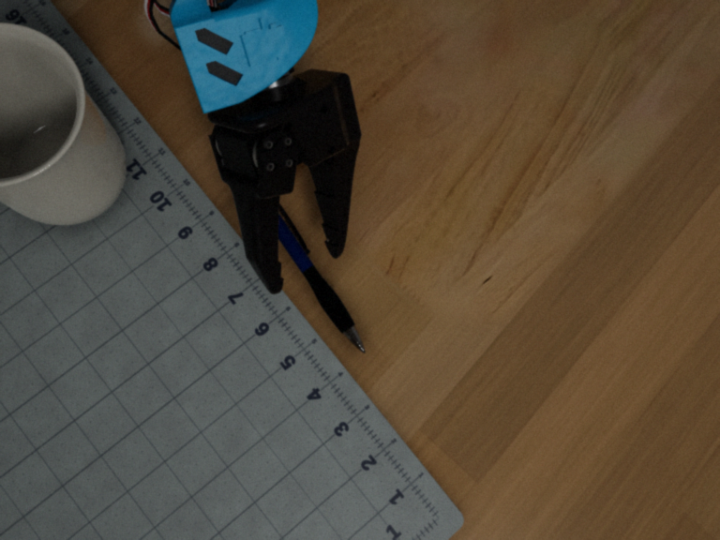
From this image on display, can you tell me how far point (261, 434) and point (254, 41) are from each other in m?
0.218

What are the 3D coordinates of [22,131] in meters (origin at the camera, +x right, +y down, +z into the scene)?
(-0.202, -0.083, 0.374)

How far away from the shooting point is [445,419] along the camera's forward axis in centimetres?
38.0

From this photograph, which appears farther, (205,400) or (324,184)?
(205,400)

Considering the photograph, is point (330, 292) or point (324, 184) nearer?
point (324, 184)

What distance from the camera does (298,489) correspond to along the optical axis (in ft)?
1.190

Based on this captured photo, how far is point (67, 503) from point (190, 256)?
0.510 feet

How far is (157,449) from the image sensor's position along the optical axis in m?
0.360

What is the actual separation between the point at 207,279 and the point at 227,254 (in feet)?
0.064

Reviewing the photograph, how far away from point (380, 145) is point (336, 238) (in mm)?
92

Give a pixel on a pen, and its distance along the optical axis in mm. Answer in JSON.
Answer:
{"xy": [330, 303], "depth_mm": 374}

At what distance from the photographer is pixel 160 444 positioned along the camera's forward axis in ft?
1.182

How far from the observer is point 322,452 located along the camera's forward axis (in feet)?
1.206

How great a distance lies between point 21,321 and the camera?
36.5 centimetres

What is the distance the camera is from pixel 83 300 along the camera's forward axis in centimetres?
37.1

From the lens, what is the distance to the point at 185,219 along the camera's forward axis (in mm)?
385

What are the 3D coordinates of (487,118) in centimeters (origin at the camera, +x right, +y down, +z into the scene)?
(8.6, -10.2, 41.9)

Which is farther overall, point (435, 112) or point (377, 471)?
point (435, 112)
